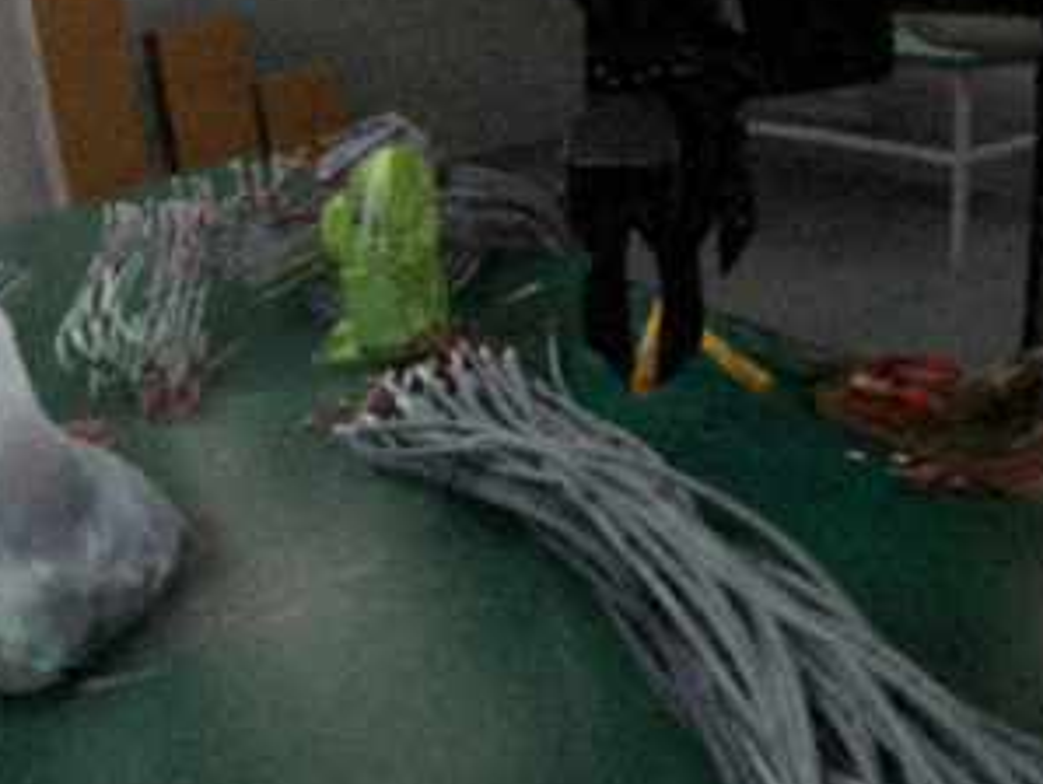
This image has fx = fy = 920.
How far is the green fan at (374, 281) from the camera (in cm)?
77.1
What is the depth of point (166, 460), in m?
0.653
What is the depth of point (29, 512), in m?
0.437
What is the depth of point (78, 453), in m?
0.487
